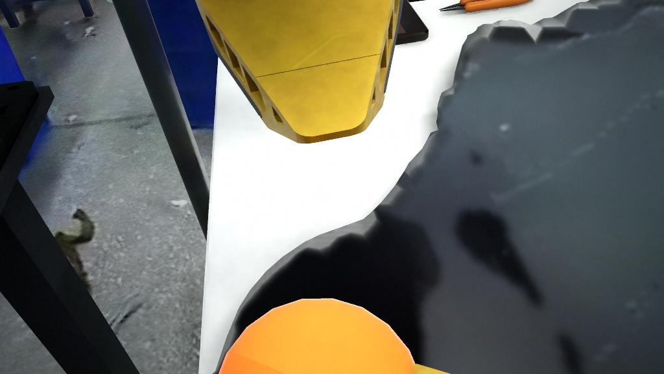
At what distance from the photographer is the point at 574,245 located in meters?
0.269

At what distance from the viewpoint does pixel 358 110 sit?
11.6cm

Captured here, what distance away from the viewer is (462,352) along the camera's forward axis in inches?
8.93

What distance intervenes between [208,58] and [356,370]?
1642mm

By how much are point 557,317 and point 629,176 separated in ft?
0.358

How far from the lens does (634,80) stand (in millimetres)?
367

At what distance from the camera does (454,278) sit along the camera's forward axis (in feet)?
0.858

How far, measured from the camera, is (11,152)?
40.5 centimetres

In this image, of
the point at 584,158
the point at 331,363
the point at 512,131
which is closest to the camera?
the point at 331,363

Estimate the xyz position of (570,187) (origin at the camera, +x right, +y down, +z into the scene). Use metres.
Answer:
(0.134, 0.001, 0.301)

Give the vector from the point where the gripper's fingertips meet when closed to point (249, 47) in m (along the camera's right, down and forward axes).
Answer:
(-0.018, -0.068, 0.038)

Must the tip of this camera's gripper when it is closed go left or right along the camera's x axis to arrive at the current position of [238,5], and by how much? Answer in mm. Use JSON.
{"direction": "left", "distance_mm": 22}

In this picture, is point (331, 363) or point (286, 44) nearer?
point (331, 363)

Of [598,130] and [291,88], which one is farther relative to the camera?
[598,130]

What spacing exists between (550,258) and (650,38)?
240 millimetres

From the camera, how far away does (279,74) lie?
0.124m

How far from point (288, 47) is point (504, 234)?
7.73 inches

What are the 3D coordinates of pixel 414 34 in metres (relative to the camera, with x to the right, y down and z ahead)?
(0.074, -0.138, 0.485)

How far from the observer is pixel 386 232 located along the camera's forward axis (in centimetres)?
28.9

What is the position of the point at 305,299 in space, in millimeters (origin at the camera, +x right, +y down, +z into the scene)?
(-5, 19, 91)

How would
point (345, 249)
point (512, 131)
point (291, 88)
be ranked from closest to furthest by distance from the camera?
point (291, 88), point (345, 249), point (512, 131)

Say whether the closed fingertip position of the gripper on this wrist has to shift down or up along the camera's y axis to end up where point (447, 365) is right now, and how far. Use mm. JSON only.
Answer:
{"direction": "down", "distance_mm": 39}

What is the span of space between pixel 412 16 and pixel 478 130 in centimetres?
20.8

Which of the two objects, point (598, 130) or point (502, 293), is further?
point (598, 130)

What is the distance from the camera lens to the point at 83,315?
522 millimetres

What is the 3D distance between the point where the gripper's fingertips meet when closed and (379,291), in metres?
0.172

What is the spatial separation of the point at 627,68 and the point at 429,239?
0.701ft
